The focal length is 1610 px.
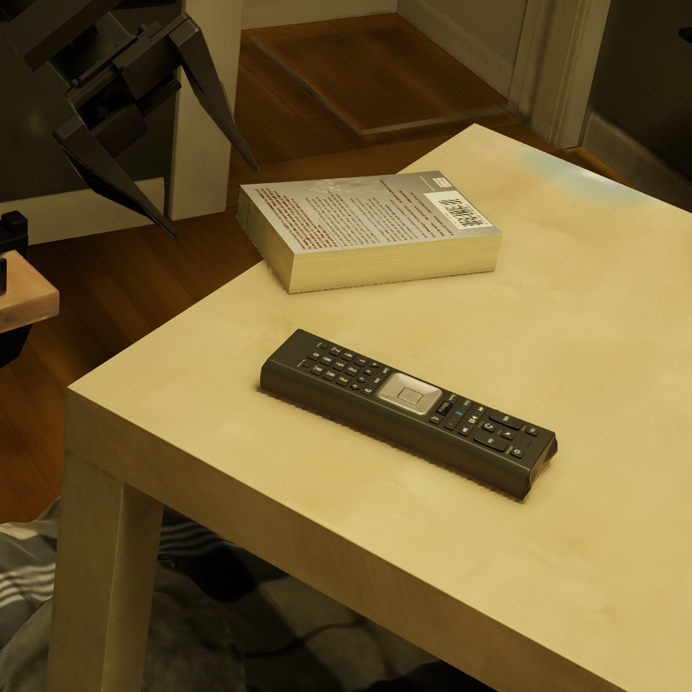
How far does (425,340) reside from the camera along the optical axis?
1.127 metres

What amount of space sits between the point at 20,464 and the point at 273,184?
151.1 cm

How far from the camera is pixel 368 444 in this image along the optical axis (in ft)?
3.341

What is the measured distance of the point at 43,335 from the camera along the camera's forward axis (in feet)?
9.576

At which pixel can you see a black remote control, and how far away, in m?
[462,445], 0.994 m

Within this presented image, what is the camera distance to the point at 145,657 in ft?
4.185

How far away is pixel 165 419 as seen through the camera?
1006 mm

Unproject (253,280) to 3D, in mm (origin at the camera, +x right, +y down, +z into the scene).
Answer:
(-66, -47, 1155)

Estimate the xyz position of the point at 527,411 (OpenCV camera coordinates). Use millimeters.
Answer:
(121, 44, 1075)

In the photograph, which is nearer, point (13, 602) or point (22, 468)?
point (13, 602)

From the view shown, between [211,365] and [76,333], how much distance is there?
1.918 m

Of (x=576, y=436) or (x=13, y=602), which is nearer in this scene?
(x=576, y=436)

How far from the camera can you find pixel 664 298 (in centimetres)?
122.7

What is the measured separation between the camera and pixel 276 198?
1.197m

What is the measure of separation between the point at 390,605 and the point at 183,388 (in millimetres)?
202

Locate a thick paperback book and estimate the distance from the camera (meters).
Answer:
(294, 218), 1.174 meters

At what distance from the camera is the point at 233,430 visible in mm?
1008

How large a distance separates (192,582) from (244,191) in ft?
1.173

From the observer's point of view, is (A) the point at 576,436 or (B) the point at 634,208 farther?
(B) the point at 634,208
